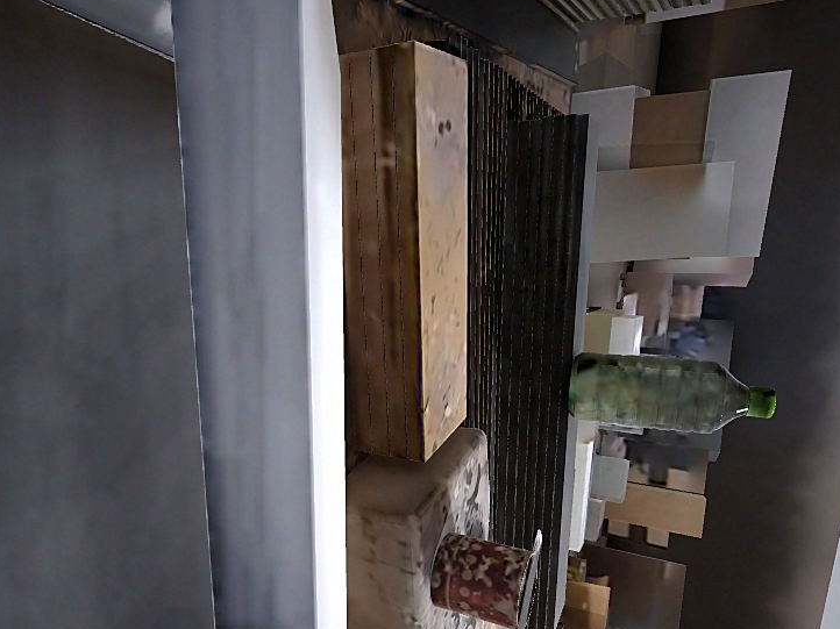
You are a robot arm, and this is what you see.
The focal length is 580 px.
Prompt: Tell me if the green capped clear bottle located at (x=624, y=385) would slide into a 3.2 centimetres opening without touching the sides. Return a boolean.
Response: False

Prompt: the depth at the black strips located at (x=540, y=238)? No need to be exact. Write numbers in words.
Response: Sixty-four centimetres

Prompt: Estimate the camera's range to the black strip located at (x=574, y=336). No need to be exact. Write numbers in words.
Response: Sixty-six centimetres

